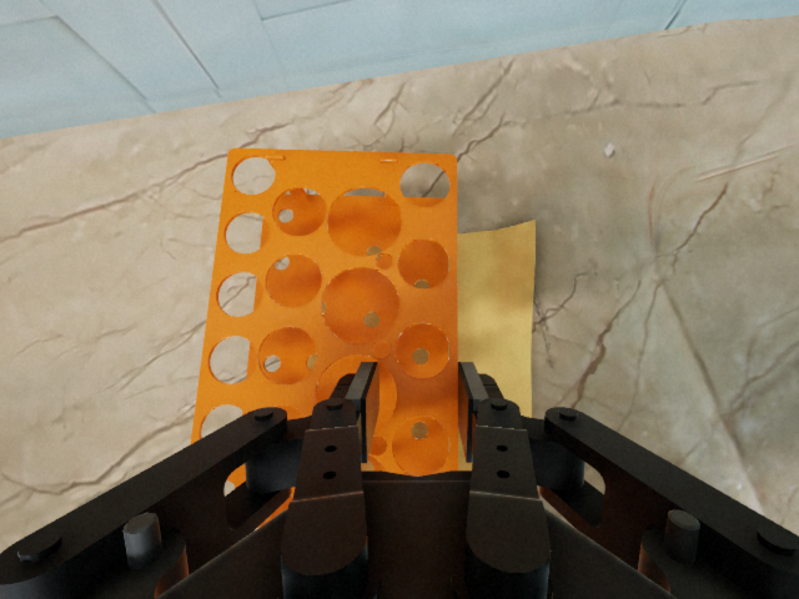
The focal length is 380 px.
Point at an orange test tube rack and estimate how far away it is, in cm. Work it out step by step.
Location: (427, 320)
Edge pixels: (207, 308), (457, 315)
Size in the image = √((457 - 207)² + (315 - 308)²) = 250 px
Physical size ≈ 9.8 cm
Distance = focal length · physical size / size in the image = 380 · 9.8 / 250 = 14.9 cm
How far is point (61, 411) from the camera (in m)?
0.22
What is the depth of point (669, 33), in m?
0.29
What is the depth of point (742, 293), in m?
0.25
